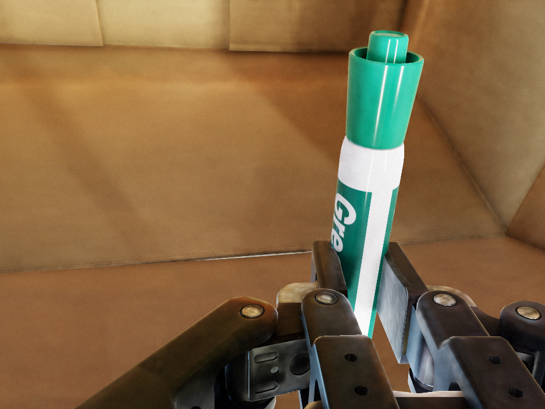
**Question:** Range to point x=456, y=51? (Unit: centimeters) A rough figure will do. Return JSON.
**Answer:** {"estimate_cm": 41}

**Question:** Roughly how much farther back than point x=454, y=401 is point x=360, y=1? (Unit: centimeters) A rough figure will do. Return JSON.
**Answer:** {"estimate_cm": 39}

**Question:** Estimate depth: point x=4, y=400. (Unit: centimeters) A rough figure will do. Return JSON.
**Answer:** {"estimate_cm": 19}

**Question:** Does point x=524, y=11 fall at a range of less than 20 centimetres from the camera? Return JSON.
**Answer:** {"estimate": false}

**Question:** depth from camera for point x=220, y=61
(Unit: centimeters) A rough figure will do. Return JSON.
**Answer:** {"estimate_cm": 48}

